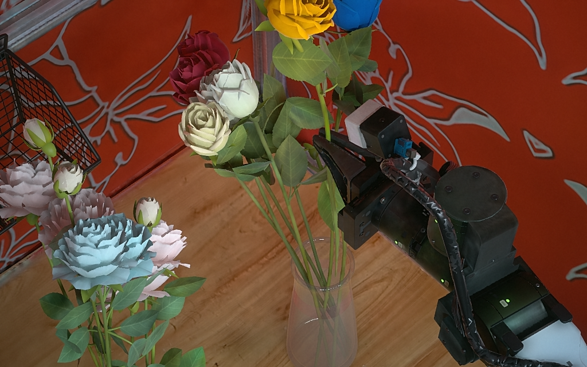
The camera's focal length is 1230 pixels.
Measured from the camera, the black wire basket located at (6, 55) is 1297 mm away.
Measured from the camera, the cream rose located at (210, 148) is 1154 mm away.
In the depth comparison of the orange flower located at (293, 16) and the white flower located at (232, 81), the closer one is the orange flower.
